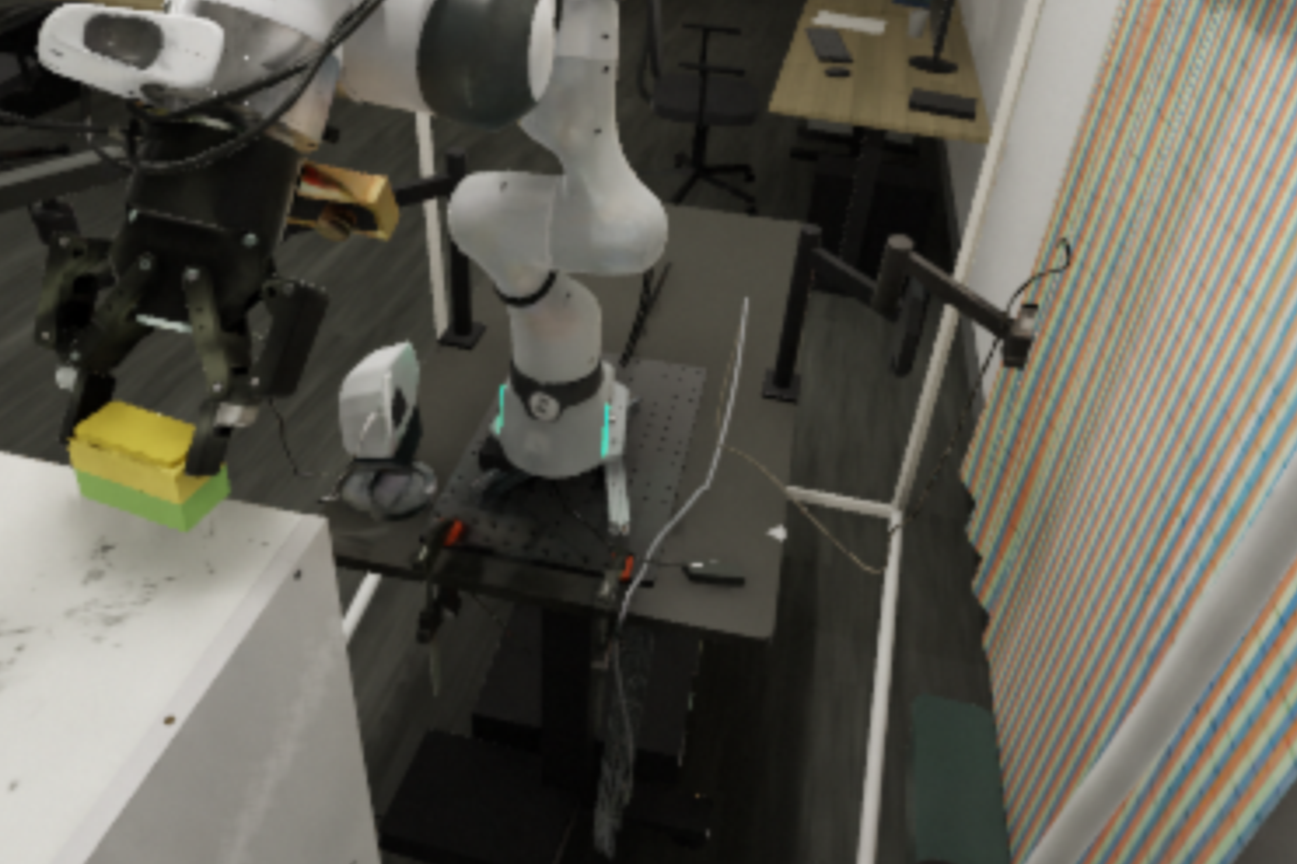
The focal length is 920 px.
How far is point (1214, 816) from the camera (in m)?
1.024
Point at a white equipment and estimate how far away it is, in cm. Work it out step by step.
Pixel: (379, 445)
Edge pixels: (372, 520), (407, 343)
Size in the image = sqrt((407 - 372)**2 + (520 - 343)**2) = 180 px
Real size ~ 23.8 cm
Distance = focal length * real size / size in the image = 920 * 23.8 / 180 = 121.6 cm
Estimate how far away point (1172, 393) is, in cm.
132.2
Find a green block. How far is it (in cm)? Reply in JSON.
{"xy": [194, 515], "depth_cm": 46.4}
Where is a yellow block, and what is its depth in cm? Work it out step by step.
Pixel: (155, 449)
Edge pixels: (129, 485), (153, 413)
Size in the image = sqrt((153 - 129)**2 + (485 - 413)**2) = 76 px
Real size ~ 3.6 cm
Distance = focal length * real size / size in the image = 920 * 3.6 / 76 = 43.6 cm
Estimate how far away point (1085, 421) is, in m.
1.670
